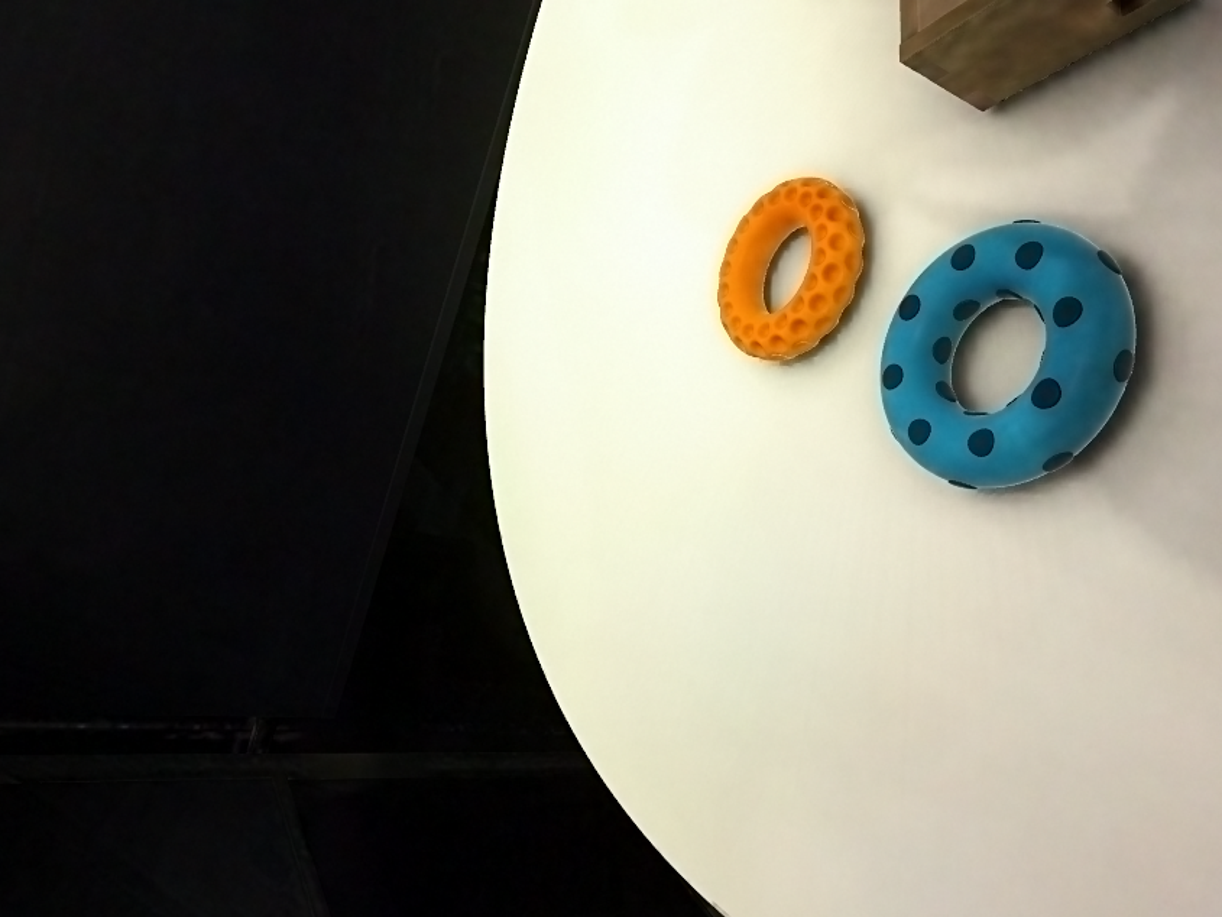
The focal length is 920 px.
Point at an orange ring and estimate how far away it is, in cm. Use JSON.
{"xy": [832, 261], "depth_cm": 40.5}
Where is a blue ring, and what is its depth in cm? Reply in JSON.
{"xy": [1099, 324], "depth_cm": 29.3}
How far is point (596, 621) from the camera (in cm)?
55.3
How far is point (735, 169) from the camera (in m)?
0.514
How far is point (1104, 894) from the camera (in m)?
0.286
